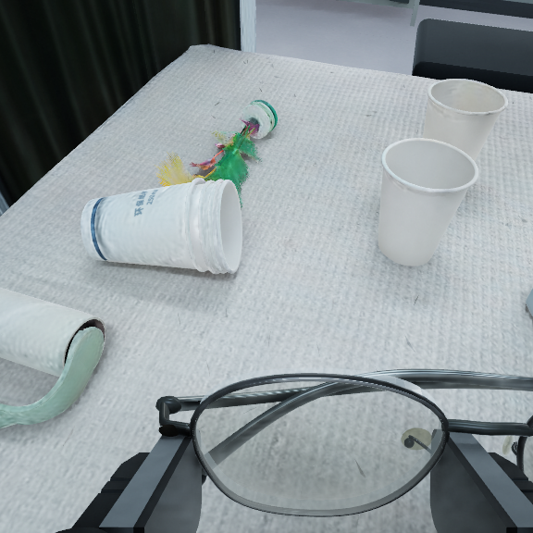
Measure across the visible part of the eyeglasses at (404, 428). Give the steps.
True size: about 2.7 cm
Edges: (404, 369), (404, 493)
Apparent size = 493 - 369 = 124 px
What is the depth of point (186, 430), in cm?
9.4
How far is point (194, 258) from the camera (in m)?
0.34
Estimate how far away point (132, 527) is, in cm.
6.7
